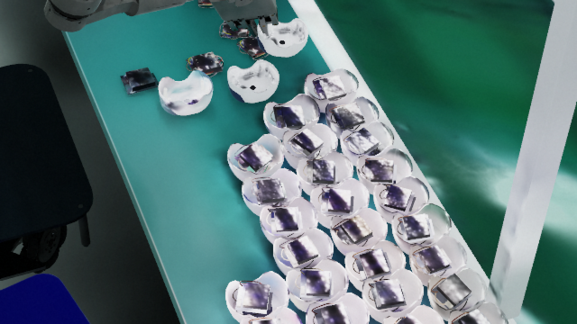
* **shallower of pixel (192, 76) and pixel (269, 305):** pixel (269, 305)
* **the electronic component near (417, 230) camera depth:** 200 centimeters
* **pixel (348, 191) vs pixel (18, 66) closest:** pixel (348, 191)
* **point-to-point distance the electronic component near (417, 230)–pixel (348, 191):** 13 centimeters
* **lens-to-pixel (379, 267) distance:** 195 centimeters
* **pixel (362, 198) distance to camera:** 207 centimeters
